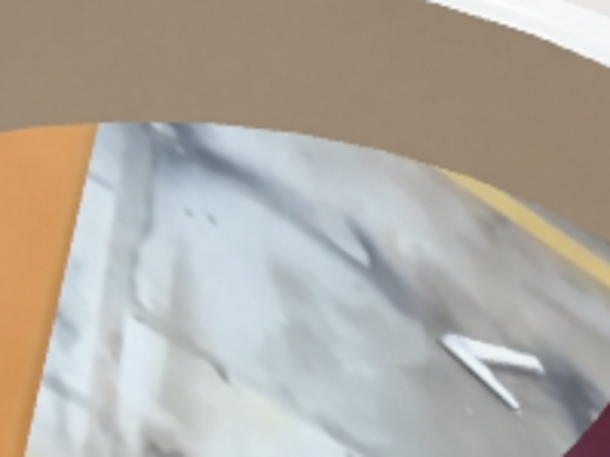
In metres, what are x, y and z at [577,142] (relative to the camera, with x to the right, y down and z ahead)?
(0.013, -0.004, 0.092)

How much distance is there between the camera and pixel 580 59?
9.0 centimetres

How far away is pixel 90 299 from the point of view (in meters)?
2.00

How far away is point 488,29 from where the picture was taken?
0.09m

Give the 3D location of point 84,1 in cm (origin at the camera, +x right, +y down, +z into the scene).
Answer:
(-1.0, -1.0, 8.9)

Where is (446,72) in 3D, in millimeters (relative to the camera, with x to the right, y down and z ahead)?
(7, -7, 91)

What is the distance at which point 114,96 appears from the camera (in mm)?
91

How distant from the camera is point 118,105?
9.1 cm

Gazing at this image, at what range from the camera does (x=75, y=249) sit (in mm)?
2061

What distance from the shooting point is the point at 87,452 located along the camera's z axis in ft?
5.86

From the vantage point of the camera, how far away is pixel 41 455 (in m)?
1.74

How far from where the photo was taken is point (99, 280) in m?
2.04
